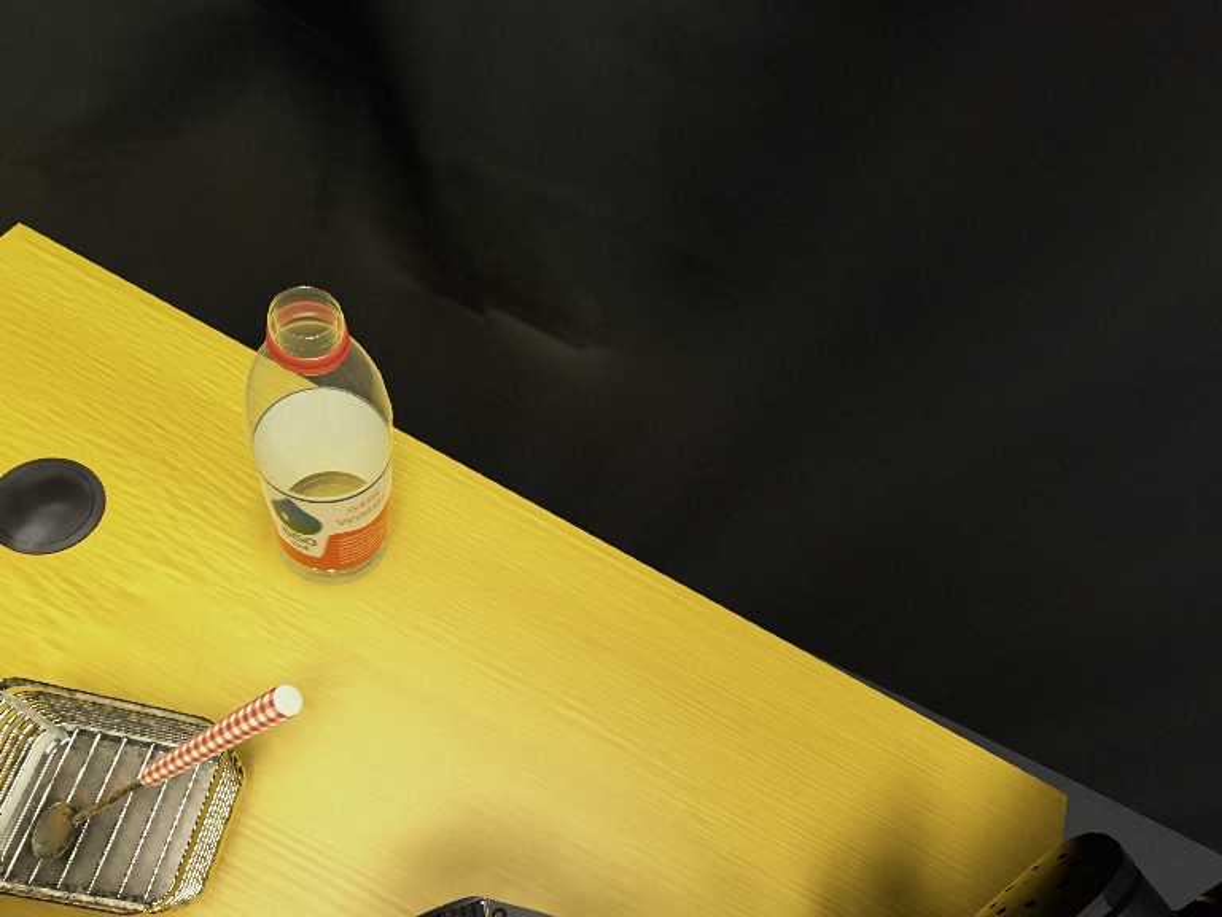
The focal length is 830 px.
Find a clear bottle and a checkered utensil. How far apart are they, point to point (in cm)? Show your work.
Clear bottle: pixel (344, 452), depth ≈ 35.8 cm
Checkered utensil: pixel (276, 699), depth ≈ 31.9 cm
Gap across the image ≈ 9.6 cm
Depth gap = 35.8 - 31.9 = 3.9 cm
Straight-line distance = √(gap across the image² + depth gap²) = √(9.6² + 3.9²) = 10.4 cm
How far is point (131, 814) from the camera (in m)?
0.407
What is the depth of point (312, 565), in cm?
45.6
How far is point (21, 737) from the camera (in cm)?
38.1
